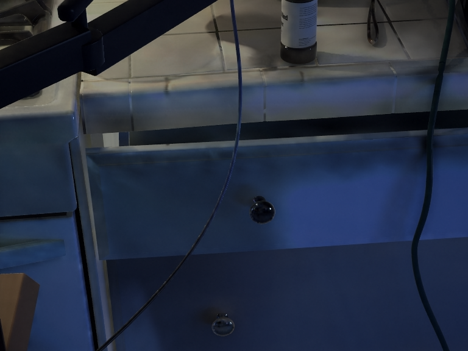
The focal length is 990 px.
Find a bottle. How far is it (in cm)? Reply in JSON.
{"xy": [300, 35], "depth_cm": 116.1}
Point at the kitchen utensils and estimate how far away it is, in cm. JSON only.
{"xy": [370, 41], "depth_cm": 121.7}
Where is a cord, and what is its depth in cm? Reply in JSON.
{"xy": [444, 347], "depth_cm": 128.9}
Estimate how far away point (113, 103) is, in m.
1.13
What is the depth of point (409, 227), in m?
1.22
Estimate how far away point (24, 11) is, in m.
1.29
